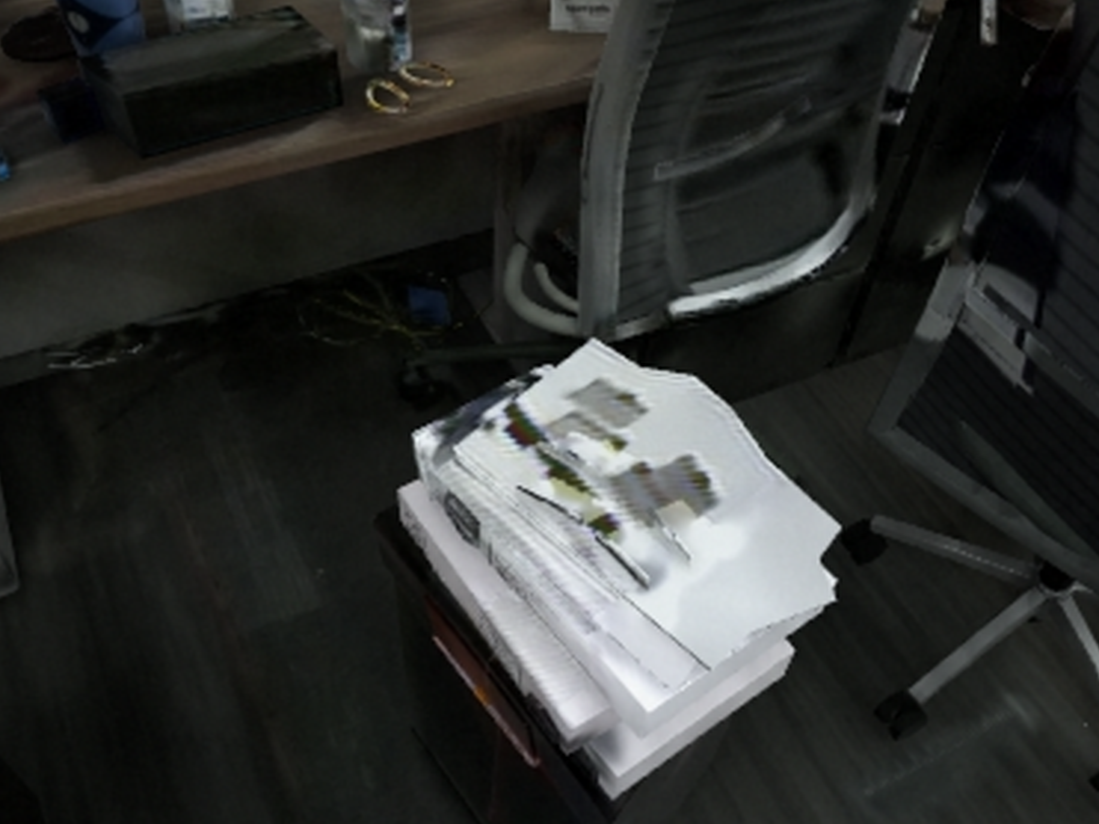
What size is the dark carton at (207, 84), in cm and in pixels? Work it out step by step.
Actual size ≈ 22.9 cm
Edge pixels: (101, 111), (337, 51)
Size in the image = √((337 - 101)² + (111 - 51)²) = 244 px
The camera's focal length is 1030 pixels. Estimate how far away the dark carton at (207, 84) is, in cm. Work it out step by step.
Depth = focal length × actual size / size in the image = 1030 × 22.9 / 244 = 96.7 cm
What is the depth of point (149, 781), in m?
1.40
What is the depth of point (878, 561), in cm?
169.3
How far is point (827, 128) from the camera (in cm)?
125.1
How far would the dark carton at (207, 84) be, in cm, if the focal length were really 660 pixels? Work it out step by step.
Depth = focal length × actual size / size in the image = 660 × 22.9 / 244 = 61.9 cm
